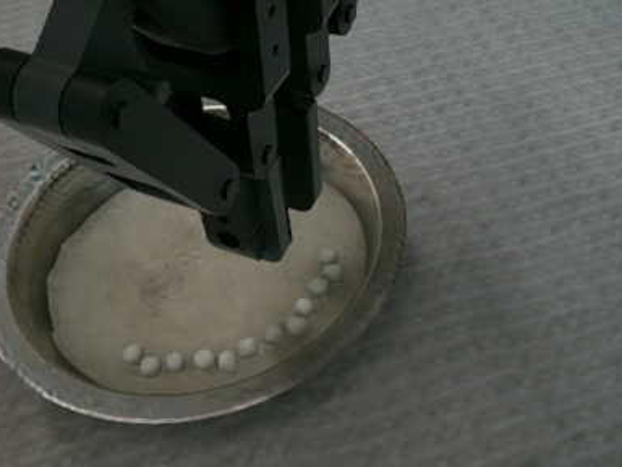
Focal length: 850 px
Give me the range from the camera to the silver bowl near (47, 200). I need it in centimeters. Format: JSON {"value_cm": 29.0}
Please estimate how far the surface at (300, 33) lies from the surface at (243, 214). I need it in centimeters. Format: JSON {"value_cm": 4.6}
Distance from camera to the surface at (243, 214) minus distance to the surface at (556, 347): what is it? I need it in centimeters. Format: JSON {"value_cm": -7.3}
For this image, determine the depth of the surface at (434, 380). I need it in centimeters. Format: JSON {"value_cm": 27.6}
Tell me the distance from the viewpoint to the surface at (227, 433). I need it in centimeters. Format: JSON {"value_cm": 26.6}
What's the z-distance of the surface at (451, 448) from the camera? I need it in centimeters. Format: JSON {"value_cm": 26.0}
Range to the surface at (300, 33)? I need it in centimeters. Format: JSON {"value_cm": 19.9}
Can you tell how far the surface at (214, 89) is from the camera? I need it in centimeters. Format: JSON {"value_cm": 18.0}
